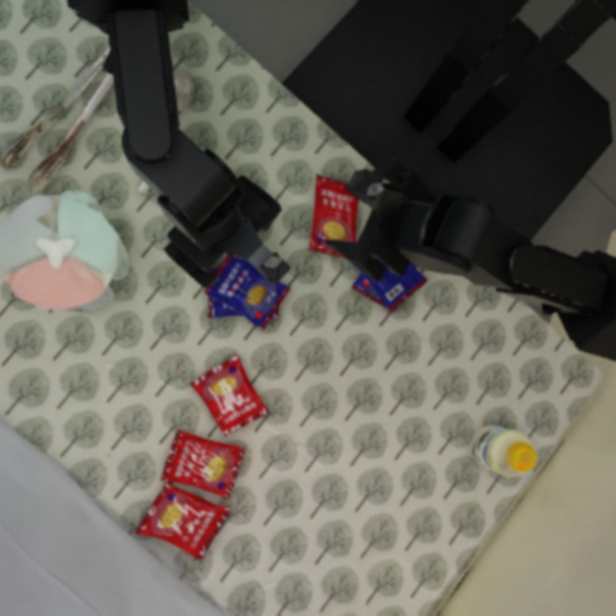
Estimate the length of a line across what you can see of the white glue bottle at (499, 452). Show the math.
Real size ≈ 5.7 cm
Endpoints: (493, 471), (507, 429)
Size in pixels = √((507 − 493)² + (471 − 429)²) = 44 px
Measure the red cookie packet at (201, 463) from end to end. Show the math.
Real size ≈ 9.5 cm
Endpoints: (169, 454), (238, 473)
Size in pixels = √((238 − 169)² + (473 − 454)²) = 72 px
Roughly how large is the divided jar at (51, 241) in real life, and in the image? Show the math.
Real size ≈ 16.3 cm
Endpoints: (26, 201), (94, 310)
Size in pixels = √((94 − 26)² + (310 − 201)²) = 128 px
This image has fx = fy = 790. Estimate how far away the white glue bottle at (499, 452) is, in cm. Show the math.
Depth = focal length × real size ÷ size in pixels = 790 × 5.7 ÷ 44 = 102.3 cm
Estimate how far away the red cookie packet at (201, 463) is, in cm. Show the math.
Depth = focal length × real size ÷ size in pixels = 790 × 9.5 ÷ 72 = 104.2 cm
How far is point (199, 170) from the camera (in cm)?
77.7
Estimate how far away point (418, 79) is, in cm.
165.5
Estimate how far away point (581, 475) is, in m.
1.021
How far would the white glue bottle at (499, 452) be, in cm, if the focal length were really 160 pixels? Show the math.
Depth = focal length × real size ÷ size in pixels = 160 × 5.7 ÷ 44 = 20.7 cm
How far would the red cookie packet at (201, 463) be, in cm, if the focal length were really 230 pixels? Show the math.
Depth = focal length × real size ÷ size in pixels = 230 × 9.5 ÷ 72 = 30.3 cm
